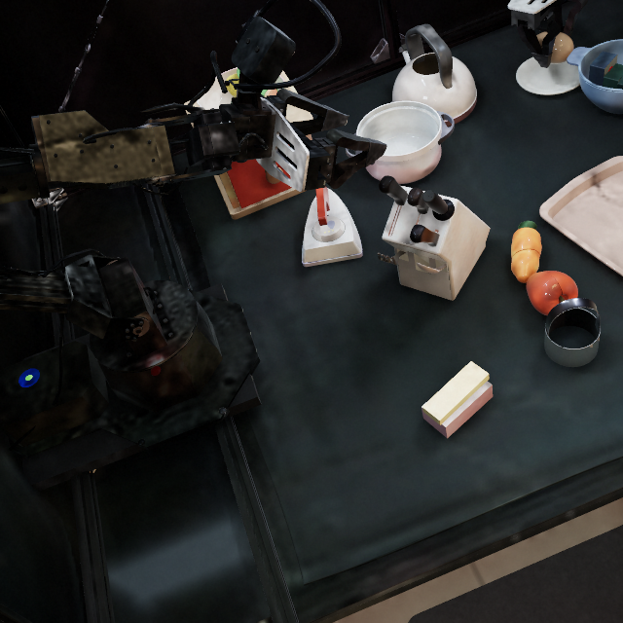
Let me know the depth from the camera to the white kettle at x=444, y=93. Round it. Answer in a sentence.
I'd say 104 centimetres.
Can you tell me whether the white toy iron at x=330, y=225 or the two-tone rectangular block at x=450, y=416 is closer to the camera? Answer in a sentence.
The closer one is the two-tone rectangular block.
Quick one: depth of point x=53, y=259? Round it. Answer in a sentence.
It's 106 centimetres away.
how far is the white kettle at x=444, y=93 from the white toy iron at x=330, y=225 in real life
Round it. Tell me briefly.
Around 27 centimetres.
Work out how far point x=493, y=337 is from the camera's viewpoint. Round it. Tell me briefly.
Estimated at 84 centimetres.
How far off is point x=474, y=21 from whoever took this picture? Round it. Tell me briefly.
119 centimetres.
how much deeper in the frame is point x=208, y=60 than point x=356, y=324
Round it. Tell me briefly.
22 centimetres.
